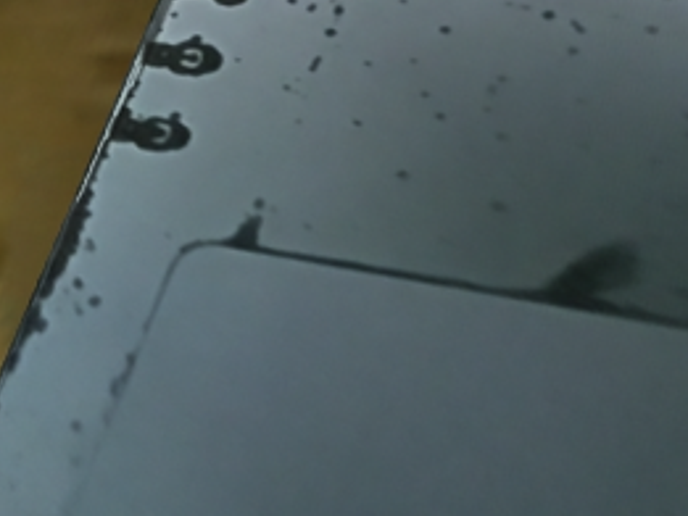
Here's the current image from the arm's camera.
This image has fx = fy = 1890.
Prompt: The spot at (148, 109) vs the spot at (502, 496), which is nearer the lens?
Response: The spot at (502, 496)

Prompt: Distance of the spot at (415, 132) from the lens?
Response: 18.4 cm

Prompt: Give me the range from the camera to the spot at (670, 269).
Response: 17.2 cm

Prompt: What's the distance from my viewpoint to the spot at (217, 238)?
Response: 18.0 cm

Prompt: How far off is the spot at (148, 109) from the spot at (196, 319)?
Response: 2.5 cm

Prompt: The spot at (204, 196) is less than 45 cm from camera, true? Reply YES or NO.
Response: YES

Prompt: In three-dimensional space, how far apart are the spot at (217, 238) and the spot at (502, 496)?
Response: 3.8 cm

Prompt: What's the camera's distance to the spot at (196, 319)?
Response: 17.5 cm

